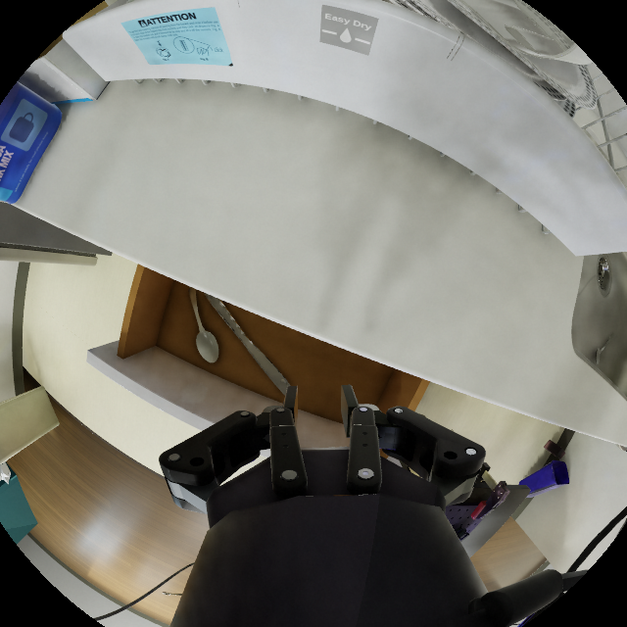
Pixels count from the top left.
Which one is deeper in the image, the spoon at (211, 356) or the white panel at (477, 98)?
spoon
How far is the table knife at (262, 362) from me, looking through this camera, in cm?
36.7
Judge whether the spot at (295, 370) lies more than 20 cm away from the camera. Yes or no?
yes
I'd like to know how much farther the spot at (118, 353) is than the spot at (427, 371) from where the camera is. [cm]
6.4
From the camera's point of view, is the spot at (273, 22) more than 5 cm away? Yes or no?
yes
